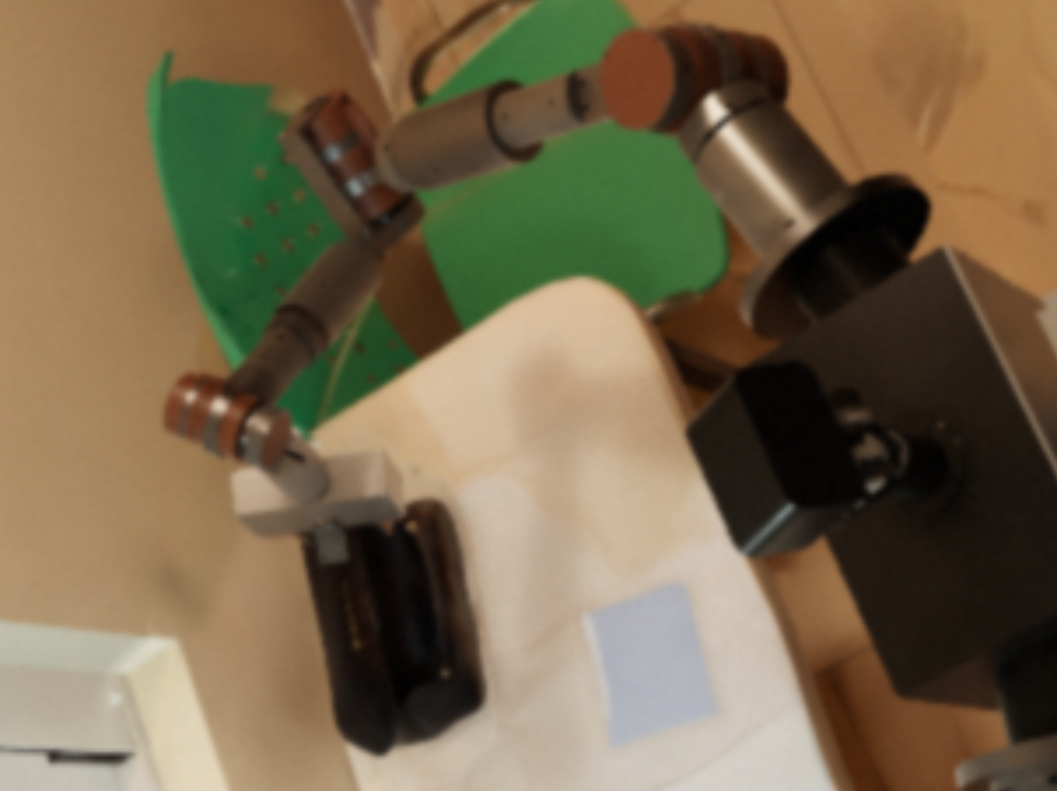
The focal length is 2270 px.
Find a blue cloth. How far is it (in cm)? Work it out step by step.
Location: (649, 649)
Edge pixels: (631, 598), (664, 731)
Size in the image = √((664 − 631)² + (731 − 598)²) = 137 px
True size ≈ 13.8 cm
Distance = focal length × true size ÷ size in the image = 2270 × 13.8 ÷ 137 = 228.7 cm
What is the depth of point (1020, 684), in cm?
166.1
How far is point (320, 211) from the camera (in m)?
2.81
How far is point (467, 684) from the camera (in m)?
2.32
